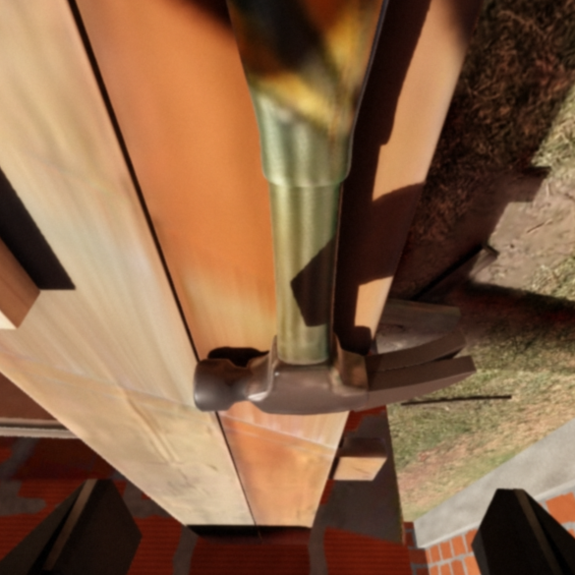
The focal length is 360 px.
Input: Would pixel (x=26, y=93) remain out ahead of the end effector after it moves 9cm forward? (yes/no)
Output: no
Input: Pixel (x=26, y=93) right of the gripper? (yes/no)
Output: no
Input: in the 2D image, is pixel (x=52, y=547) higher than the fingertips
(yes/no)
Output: no
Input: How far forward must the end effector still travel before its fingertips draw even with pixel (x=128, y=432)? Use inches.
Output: ~5.2in
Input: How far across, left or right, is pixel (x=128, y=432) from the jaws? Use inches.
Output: left by 5.6in
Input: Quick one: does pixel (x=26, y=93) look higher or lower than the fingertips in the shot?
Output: higher
